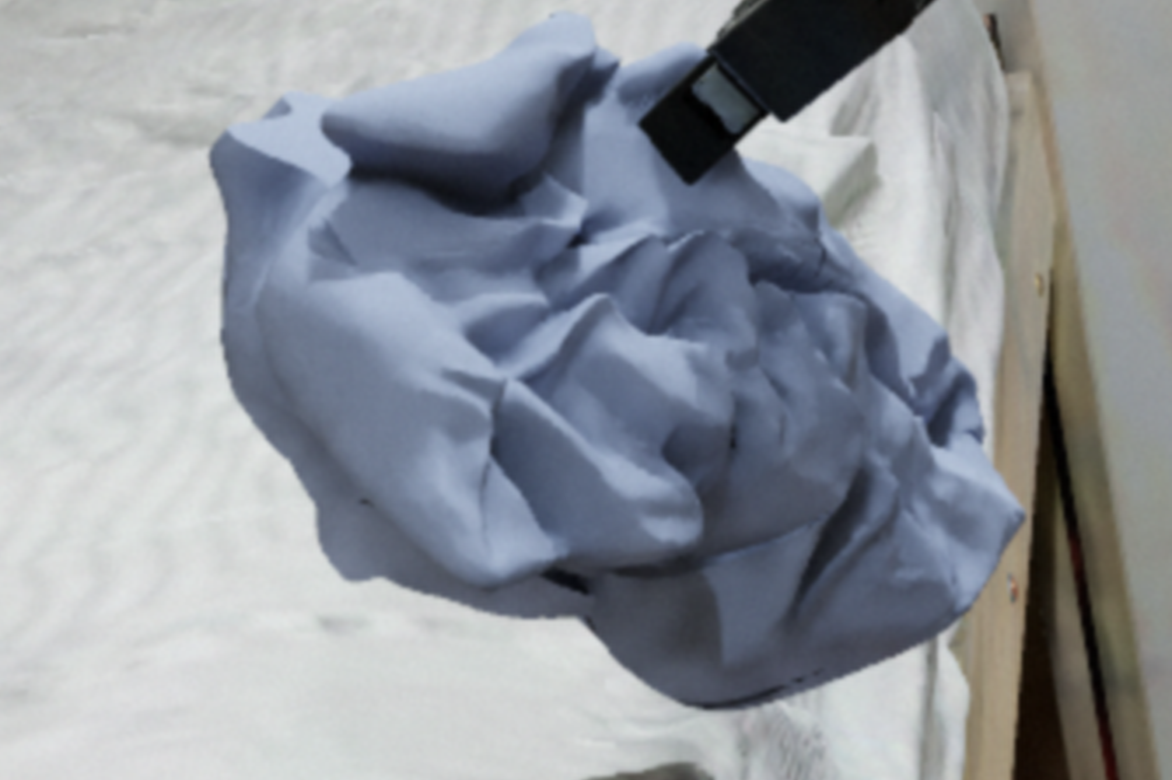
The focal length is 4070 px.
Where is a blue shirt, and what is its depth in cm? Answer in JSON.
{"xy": [484, 438], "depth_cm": 96.4}
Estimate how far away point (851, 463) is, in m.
1.048
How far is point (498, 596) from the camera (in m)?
1.063
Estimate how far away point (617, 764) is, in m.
1.239
